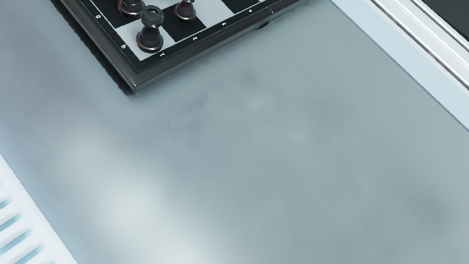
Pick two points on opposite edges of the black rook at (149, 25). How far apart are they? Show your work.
Actual span ≈ 3.4 cm
Opposite edges: (149, 5), (149, 53)
Span in pixels = 53 − 5 = 48 px
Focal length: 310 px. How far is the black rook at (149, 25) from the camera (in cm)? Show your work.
Distance from the camera = focal length × actual span ÷ span in pixels = 310 × 3.4 ÷ 48 = 22.0 cm
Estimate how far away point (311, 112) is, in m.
0.27
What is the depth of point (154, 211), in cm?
19.9
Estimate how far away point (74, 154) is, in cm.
20.1
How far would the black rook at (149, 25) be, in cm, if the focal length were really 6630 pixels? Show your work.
Distance from the camera = focal length × actual span ÷ span in pixels = 6630 × 3.4 ÷ 48 = 469.6 cm
